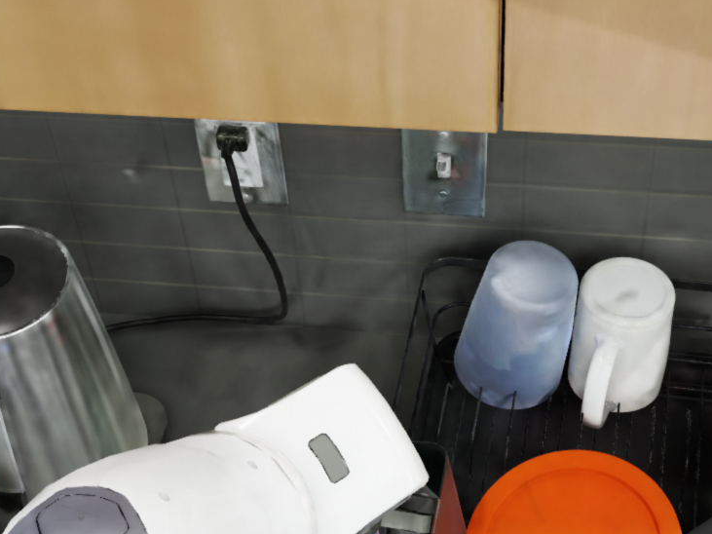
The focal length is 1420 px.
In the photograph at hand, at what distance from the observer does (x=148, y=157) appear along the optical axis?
3.829ft

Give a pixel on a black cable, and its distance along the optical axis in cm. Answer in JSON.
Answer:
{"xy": [242, 320], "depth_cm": 128.7}

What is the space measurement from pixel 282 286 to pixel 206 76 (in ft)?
1.643

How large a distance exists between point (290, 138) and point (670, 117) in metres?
0.494

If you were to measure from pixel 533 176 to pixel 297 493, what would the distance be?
57.1 cm

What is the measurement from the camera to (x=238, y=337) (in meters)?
1.291

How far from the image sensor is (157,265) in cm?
126.3

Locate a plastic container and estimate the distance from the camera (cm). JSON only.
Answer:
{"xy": [508, 293], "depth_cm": 106.6}

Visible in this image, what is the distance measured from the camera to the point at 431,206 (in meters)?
1.152

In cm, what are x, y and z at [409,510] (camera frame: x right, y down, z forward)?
(2.7, 12.4, 72.3)

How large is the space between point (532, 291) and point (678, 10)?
0.455 metres

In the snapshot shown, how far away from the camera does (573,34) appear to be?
0.653 metres

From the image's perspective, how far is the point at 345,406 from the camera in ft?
2.026

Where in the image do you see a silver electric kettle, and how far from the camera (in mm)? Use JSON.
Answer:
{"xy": [12, 358], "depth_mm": 1004}

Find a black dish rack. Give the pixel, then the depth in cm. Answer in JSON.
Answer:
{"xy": [698, 286], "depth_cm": 113.8}

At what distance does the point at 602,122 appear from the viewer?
68.7cm

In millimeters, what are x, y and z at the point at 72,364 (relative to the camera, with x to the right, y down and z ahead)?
(-209, 72, 1042)

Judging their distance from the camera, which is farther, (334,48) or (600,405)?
(600,405)

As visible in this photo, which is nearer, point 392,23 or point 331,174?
point 392,23

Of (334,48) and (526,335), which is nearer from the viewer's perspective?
(334,48)

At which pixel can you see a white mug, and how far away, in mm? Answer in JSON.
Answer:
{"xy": [617, 327], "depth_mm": 1080}

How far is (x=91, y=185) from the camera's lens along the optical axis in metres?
1.201
